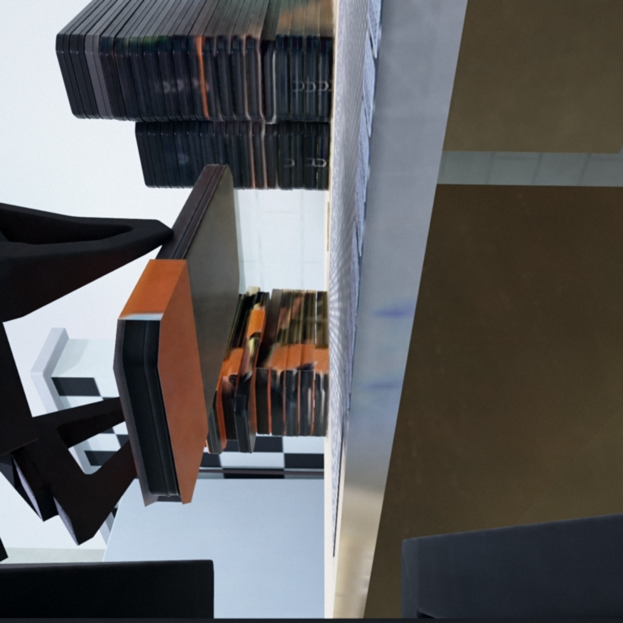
For pointing at the orange black box seen at <185, 391>, the required shift in the wrist image is up.
In this image, the orange black box seen at <185, 391> sits on the gripper's left.
Centering the claw on the spot at pixel <76, 273> means moving it 78 mm left and 61 mm up.
Measured at the fingertips, my distance to the spot at pixel <3, 288> is 131 mm.
Only counting the approach direction, the orange black box seen at <185, 391> is forward of the fingertip plane by 122 mm.
Counting only the direction the gripper points, the spot at pixel <190, 459> is ahead of the jaw tips by 133 mm.
